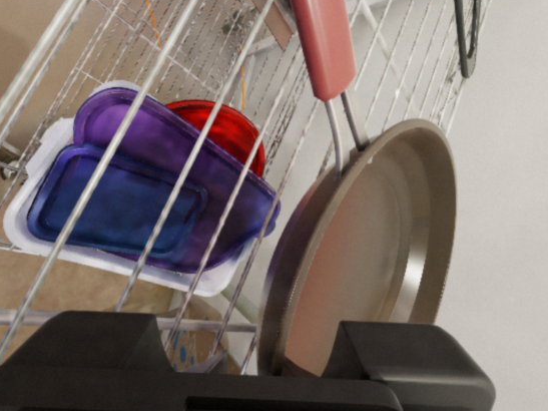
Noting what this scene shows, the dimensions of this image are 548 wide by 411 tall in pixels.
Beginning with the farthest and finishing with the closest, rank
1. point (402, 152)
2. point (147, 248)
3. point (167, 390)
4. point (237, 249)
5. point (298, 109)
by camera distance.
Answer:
1. point (298, 109)
2. point (237, 249)
3. point (402, 152)
4. point (147, 248)
5. point (167, 390)

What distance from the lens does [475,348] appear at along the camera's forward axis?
0.509 m

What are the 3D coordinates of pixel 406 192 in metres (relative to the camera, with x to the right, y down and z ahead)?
(0.129, -0.016, 0.258)

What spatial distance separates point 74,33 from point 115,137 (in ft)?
3.428

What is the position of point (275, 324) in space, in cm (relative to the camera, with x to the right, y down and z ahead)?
(-0.1, 5.2, 11.8)

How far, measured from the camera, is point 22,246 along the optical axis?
21.0 cm

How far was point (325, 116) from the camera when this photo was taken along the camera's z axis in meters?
0.803

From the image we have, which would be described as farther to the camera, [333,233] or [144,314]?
[333,233]

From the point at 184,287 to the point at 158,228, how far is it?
0.878 ft

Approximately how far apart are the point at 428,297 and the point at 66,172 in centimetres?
39.0

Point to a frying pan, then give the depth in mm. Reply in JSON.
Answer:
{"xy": [377, 267], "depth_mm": 258}

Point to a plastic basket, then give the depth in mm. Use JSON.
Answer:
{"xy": [29, 188], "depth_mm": 202}

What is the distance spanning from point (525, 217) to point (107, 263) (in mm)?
663

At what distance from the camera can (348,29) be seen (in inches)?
3.71

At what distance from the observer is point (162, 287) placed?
1.169 meters

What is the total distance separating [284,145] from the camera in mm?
914

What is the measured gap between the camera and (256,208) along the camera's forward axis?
36.9 cm

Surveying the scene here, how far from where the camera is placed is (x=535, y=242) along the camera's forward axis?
47.2 centimetres

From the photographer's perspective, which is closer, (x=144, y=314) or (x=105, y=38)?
(x=144, y=314)
